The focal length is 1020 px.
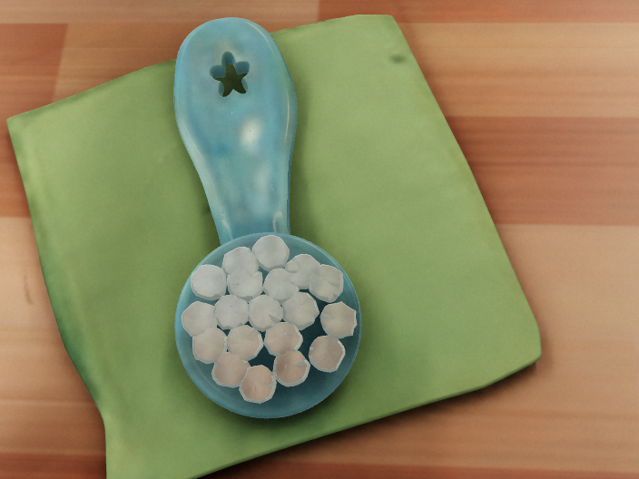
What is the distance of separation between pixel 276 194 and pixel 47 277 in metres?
0.057

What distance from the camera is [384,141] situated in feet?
0.815

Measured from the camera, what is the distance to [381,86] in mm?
256

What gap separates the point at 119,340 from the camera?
0.230 m

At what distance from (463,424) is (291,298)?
1.91 inches

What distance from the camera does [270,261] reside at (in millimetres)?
207

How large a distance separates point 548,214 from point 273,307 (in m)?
0.076

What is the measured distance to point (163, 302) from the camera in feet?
0.764

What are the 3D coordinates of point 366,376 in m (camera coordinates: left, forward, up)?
(-0.010, 0.222, -0.030)

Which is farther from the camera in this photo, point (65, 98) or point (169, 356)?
point (65, 98)

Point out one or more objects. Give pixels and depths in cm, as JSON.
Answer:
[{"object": "light blue brush", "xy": [271, 304], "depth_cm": 20.5}]

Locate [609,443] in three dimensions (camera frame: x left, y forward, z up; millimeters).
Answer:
(-62, 216, -43)

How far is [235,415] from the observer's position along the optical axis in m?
0.219

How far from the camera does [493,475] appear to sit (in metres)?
0.215

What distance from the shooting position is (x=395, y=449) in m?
0.219

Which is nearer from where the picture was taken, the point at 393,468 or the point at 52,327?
the point at 393,468

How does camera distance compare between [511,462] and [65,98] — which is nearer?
[511,462]

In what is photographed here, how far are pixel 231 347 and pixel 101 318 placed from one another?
44 millimetres
